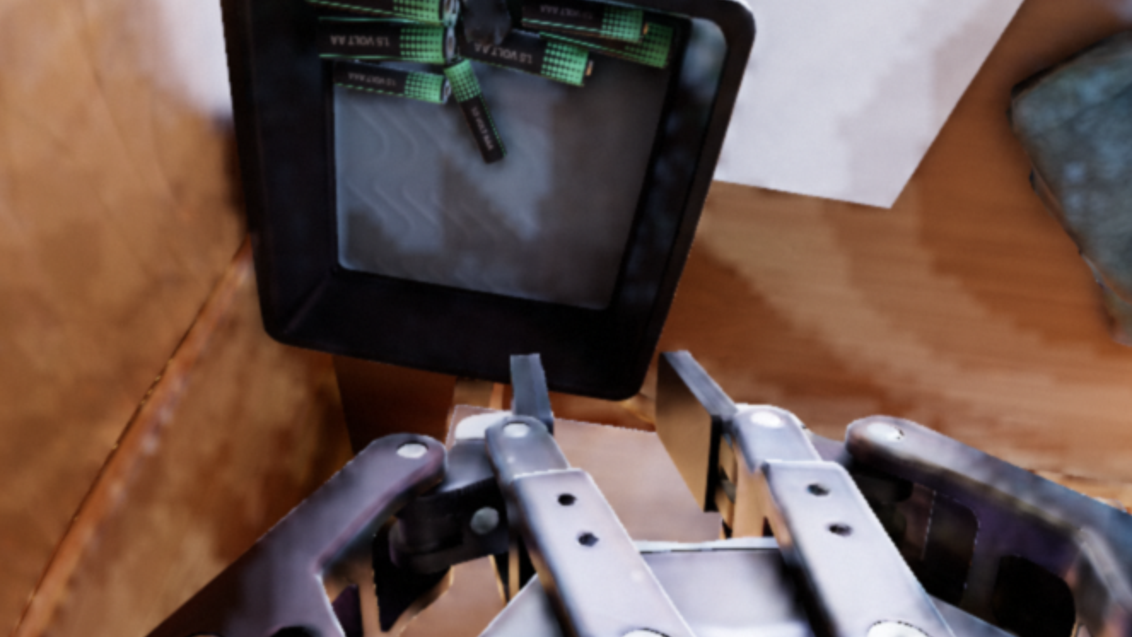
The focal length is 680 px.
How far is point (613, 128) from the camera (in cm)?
28.3
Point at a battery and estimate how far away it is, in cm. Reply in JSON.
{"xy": [489, 134], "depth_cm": 28.1}
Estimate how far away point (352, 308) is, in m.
0.33
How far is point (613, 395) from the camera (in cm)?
31.1
